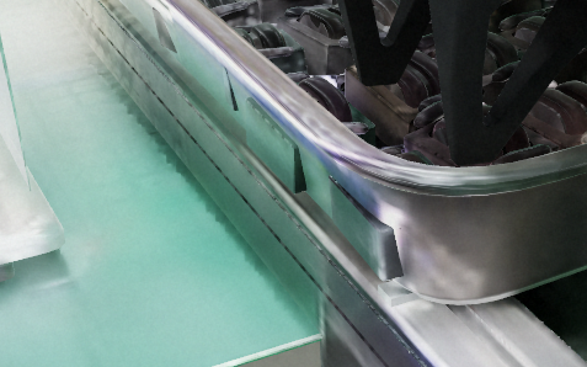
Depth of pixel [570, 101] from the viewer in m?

0.42

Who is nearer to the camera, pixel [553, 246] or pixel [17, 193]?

pixel [553, 246]

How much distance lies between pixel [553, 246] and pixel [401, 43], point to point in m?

0.09

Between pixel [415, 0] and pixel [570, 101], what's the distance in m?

0.07

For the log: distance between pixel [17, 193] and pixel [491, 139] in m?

0.23

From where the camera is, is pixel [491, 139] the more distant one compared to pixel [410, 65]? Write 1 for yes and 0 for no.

0

